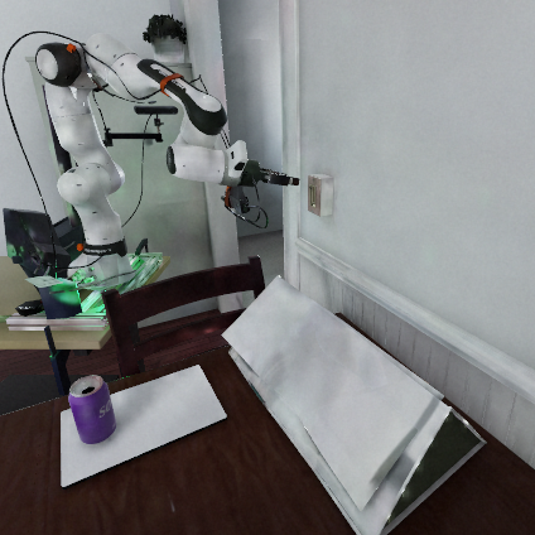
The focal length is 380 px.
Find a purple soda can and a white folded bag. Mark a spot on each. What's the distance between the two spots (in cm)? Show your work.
Purple soda can: pixel (81, 400), depth ≈ 67.9 cm
White folded bag: pixel (309, 360), depth ≈ 79.9 cm
Offset across the image ≈ 41.7 cm
Depth offset = 79.9 - 67.9 = 12.0 cm
Distance = √(offset across the image² + depth offset²) = √(41.7² + 12.0²) = 43.4 cm
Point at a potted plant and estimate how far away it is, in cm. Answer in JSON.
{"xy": [172, 39], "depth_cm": 211.3}
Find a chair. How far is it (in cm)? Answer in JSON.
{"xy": [119, 307], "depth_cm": 91.4}
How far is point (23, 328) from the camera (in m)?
1.075
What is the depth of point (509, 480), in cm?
66.2
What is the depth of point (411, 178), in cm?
83.0
